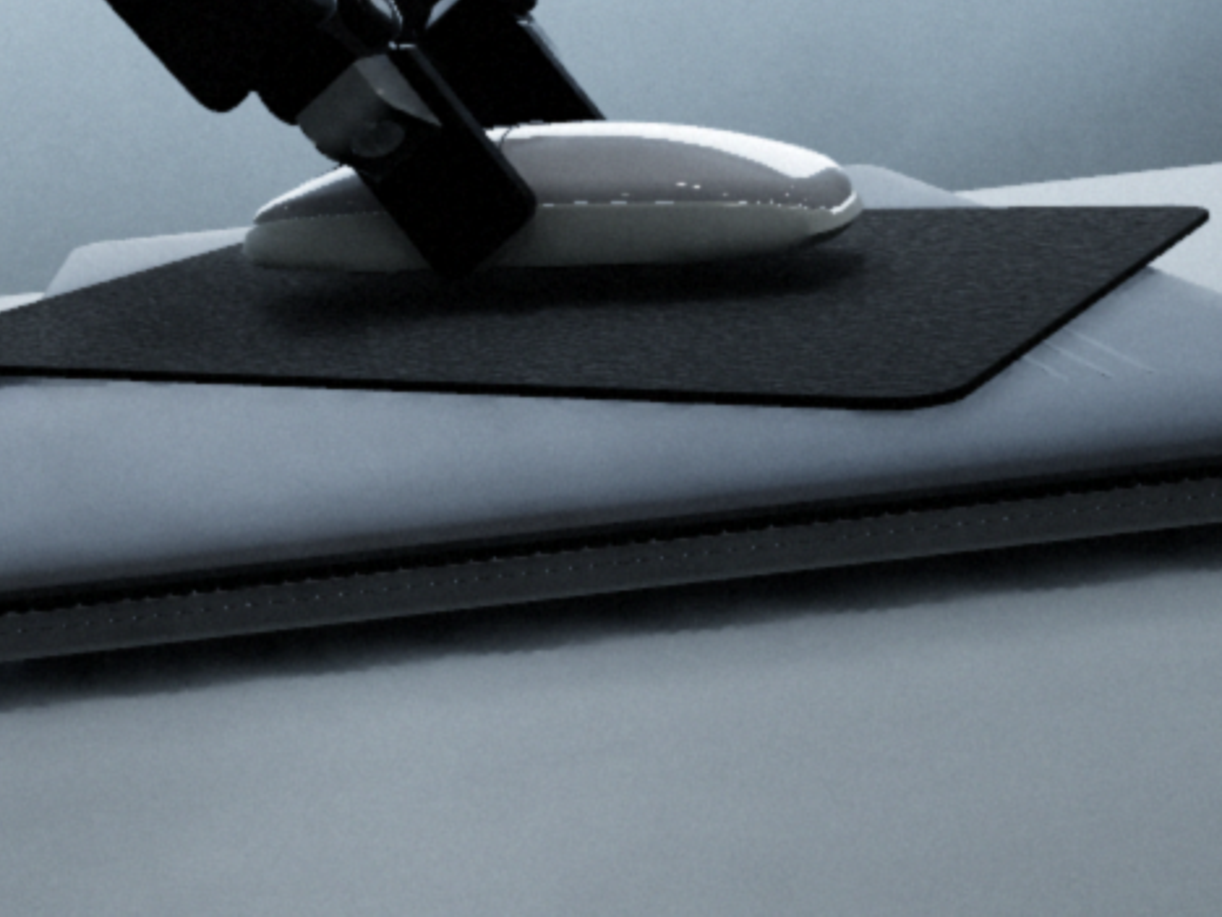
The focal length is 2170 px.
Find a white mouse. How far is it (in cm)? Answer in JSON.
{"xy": [813, 199], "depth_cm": 37.2}
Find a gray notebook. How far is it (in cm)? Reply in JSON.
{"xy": [1147, 419], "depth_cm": 27.5}
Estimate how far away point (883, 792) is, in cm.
21.0
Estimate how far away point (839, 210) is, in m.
0.38
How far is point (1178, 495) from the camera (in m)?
0.26
